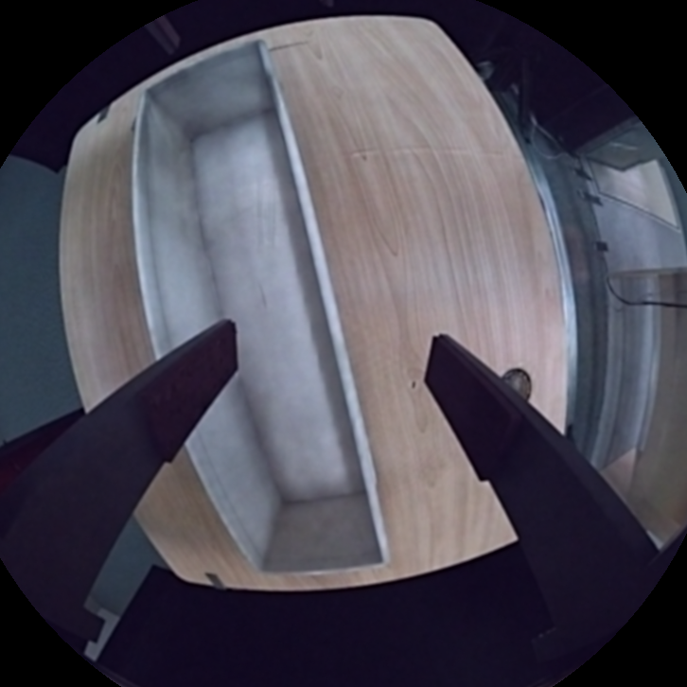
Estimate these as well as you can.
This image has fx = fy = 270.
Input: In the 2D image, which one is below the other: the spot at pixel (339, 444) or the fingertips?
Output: In the 2D image, the spot at pixel (339, 444) is below the fingertips.
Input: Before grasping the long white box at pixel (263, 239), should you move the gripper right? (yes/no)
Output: No
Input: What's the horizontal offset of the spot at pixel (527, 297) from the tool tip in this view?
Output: Roughly 7.5 in right.
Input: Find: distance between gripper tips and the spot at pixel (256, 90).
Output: Around 10.0 in, I'd say.
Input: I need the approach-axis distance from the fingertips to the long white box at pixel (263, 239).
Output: Estimated 5.0 in.
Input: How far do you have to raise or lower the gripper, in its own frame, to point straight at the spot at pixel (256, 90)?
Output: The gripper should go 8.0 in up.
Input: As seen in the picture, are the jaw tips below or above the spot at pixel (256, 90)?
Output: In the picture, the jaw tips are below the spot at pixel (256, 90).
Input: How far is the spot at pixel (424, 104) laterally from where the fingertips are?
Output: 3.6 in right, more or less.
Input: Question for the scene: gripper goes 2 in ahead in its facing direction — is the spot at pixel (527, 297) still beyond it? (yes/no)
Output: Yes
